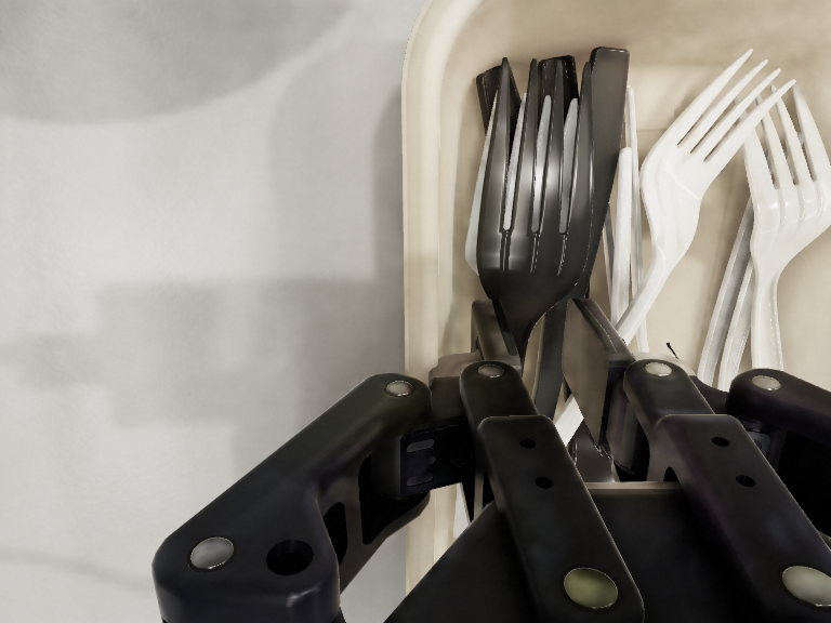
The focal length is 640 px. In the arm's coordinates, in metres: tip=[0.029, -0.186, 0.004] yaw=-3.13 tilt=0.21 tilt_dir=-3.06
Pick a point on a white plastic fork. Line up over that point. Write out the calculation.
White plastic fork: at (778, 242)
Where the gripper would land: (523, 325)
Error right in the picture ≈ 0.077 m
Error up in the picture ≈ 0.018 m
Picture right, in the arm's axes = (cos(yaw), sin(yaw)) = (cos(-3.13), sin(-3.13)) = (-1.000, -0.012)
Picture up, in the arm's axes = (-sin(yaw), cos(yaw)) = (0.012, -1.000)
Move = error right × picture right + error up × picture up = 0.077 × (-1.000, -0.012) + 0.018 × (0.012, -1.000) = (-0.077, -0.019) m
Goal = tip + move = (0.029, -0.186) + (-0.077, -0.019) = (-0.048, -0.205) m
Length of the move = √((-0.077)² + (-0.019)²) = 0.079 m
Lined up before moving (within 0.02 m)? 0.079 ≥ 0.02, so no
